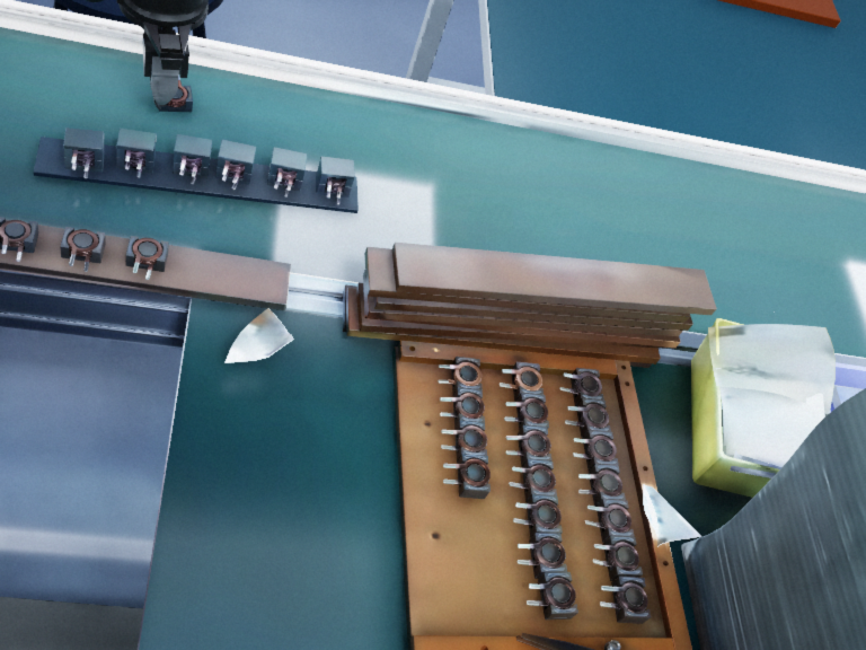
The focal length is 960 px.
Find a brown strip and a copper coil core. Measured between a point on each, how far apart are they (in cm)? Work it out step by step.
Brown strip: at (266, 274), depth: about 86.8 cm
Copper coil core: at (531, 436), depth: about 82.8 cm
Difference in the image plane: about 27.5 cm
Depth difference = 86.8 - 82.8 = 4.0 cm
Distance = sqrt(difference in the image plane^2 + depth difference^2) = sqrt(27.5^2 + 4.0^2) = 27.8 cm
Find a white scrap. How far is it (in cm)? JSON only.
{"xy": [268, 330], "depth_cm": 82.1}
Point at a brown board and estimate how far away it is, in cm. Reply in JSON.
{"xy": [479, 278], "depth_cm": 83.4}
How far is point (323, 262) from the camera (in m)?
0.91
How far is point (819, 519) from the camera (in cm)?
66.0
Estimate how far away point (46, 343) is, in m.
1.62
